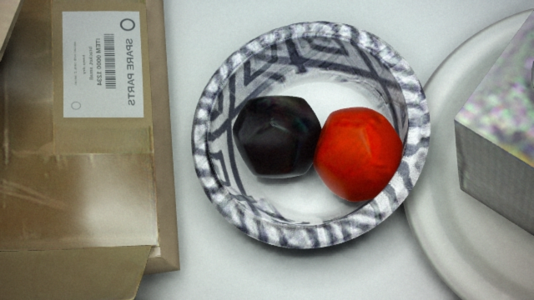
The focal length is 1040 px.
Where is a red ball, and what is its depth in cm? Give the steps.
Position in the image: (370, 144)
Edges: (336, 194), (377, 112)
Apparent size = √((377 - 336)² + (194 - 112)²) = 92 px
Real size ≈ 5.8 cm
Depth = focal length · real size / apparent size = 1040 · 5.8 / 92 = 65.6 cm
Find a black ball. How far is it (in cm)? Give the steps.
Position in the image: (288, 146)
Edges: (277, 95), (277, 178)
Apparent size = 178 - 95 = 83 px
Real size ≈ 5.2 cm
Depth = focal length · real size / apparent size = 1040 · 5.2 / 83 = 65.2 cm
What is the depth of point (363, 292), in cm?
65.3
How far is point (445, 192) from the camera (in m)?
0.658
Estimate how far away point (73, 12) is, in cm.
68.4
